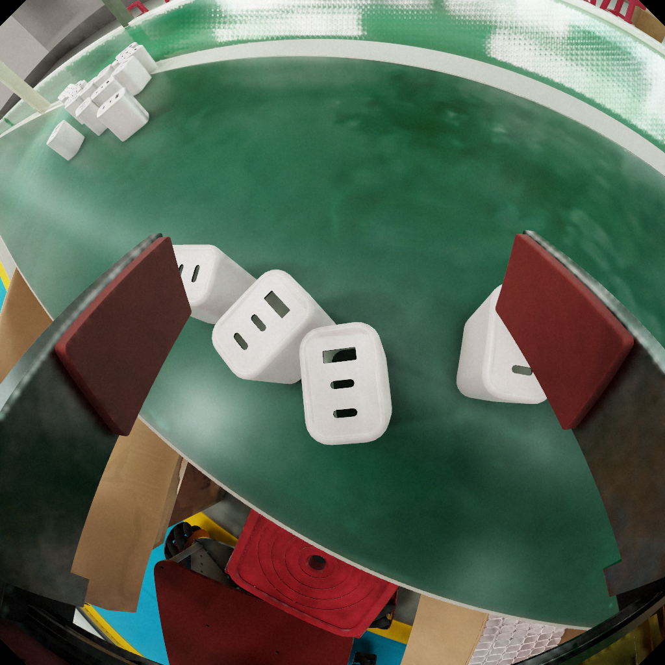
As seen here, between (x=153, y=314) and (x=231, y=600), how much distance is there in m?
0.798

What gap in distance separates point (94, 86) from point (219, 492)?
3.560 feet

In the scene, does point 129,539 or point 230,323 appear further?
point 129,539

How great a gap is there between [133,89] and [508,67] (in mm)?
469

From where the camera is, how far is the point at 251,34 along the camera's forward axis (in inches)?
10.52

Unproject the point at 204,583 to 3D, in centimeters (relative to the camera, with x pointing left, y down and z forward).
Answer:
(30.5, 60.0, 53.0)

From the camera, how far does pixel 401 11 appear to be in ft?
0.740

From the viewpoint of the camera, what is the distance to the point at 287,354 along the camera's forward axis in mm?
121

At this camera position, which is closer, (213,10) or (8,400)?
(8,400)

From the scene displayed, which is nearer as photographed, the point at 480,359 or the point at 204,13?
the point at 480,359

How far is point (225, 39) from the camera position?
0.918 ft

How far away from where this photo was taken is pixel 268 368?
0.386ft

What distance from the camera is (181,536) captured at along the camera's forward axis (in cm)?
75.5

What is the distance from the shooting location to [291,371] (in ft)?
0.465

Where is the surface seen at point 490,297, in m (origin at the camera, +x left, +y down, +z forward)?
(-0.058, -0.013, 0.104)

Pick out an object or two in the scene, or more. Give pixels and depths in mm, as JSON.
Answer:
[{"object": "white charger", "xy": [254, 338], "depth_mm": 118}]

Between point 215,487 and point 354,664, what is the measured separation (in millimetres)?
759

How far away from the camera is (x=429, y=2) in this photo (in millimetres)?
224
